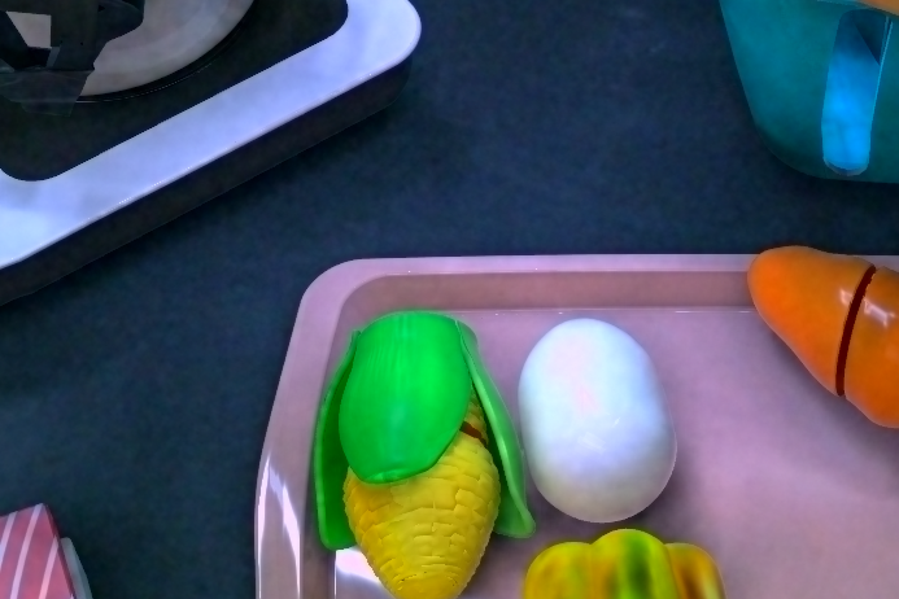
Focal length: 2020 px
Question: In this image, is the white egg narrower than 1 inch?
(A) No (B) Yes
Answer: A

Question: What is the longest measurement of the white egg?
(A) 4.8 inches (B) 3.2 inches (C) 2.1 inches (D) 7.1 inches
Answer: C

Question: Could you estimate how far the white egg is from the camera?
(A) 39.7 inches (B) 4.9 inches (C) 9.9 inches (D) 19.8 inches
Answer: D

